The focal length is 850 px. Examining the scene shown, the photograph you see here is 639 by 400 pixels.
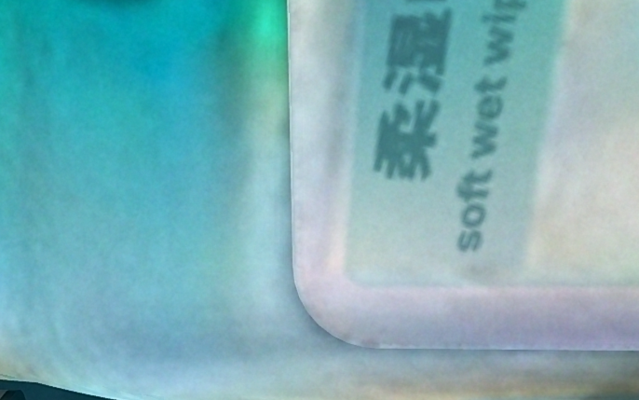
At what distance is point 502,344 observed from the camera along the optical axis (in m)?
0.11

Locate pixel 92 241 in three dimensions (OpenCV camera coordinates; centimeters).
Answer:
(-3.0, 0.6, 11.3)

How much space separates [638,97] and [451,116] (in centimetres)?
2.3

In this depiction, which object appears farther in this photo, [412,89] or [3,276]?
[3,276]

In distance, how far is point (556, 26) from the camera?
0.10m

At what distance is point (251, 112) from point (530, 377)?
0.175 ft

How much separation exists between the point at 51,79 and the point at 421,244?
52mm

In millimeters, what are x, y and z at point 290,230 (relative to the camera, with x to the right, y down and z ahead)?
(-4, 4, 110)

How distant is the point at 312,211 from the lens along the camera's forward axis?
10.4 centimetres

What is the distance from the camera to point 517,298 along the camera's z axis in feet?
0.35

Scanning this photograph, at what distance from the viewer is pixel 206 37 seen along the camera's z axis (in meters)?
0.10

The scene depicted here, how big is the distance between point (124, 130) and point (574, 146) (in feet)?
0.18

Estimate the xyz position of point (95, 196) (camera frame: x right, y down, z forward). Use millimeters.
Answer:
(-29, 0, 111)

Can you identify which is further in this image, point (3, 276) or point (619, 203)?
point (3, 276)

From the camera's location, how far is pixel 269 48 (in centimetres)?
10.4

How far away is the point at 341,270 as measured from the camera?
10.6 cm

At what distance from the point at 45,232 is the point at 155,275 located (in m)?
0.02

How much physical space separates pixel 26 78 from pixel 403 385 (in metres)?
0.07

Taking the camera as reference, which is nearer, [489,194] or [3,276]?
[489,194]

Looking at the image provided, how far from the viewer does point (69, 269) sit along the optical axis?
0.12 meters

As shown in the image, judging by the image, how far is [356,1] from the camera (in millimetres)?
100
